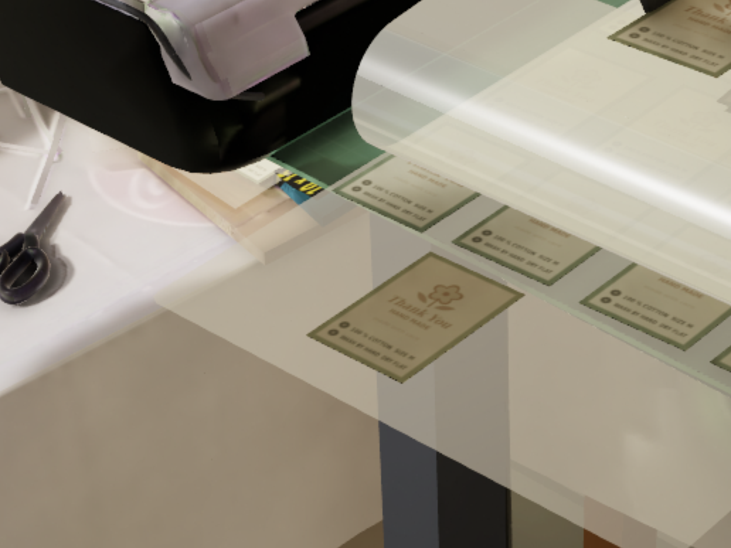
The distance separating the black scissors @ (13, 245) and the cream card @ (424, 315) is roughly 0.564 meters.
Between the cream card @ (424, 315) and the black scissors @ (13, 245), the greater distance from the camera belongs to the black scissors.
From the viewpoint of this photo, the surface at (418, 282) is 0.781 meters away.
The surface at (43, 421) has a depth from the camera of 1.216 meters.
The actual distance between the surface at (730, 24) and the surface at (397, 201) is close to 0.141 meters.
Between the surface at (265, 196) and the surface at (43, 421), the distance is 0.197 meters.
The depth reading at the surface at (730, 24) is 0.764 meters.
